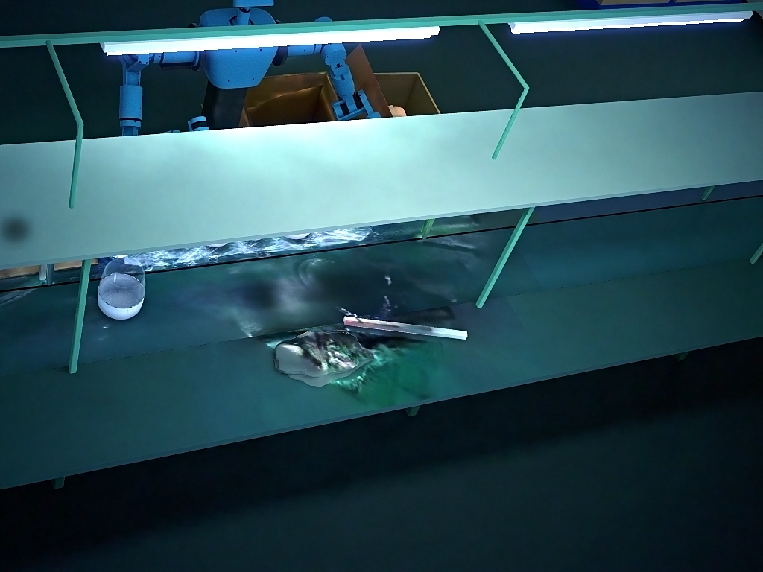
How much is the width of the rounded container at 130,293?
About 0.16 m across.

